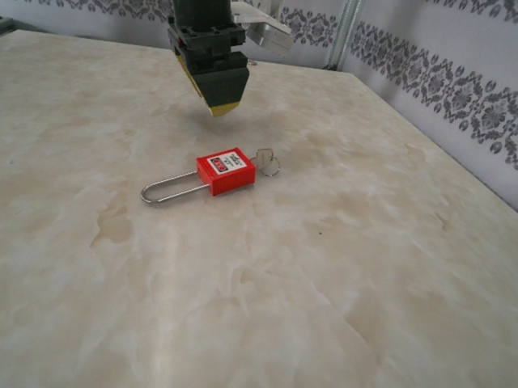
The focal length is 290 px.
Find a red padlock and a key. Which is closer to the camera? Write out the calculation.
Red padlock: at (237, 172), depth ≈ 26.8 cm
Key: at (260, 162), depth ≈ 30.0 cm
Comparison: 26.8 < 30.0
Closer to the camera: red padlock
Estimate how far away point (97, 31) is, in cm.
64.4
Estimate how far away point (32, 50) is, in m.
0.48
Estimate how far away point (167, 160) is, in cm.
30.4
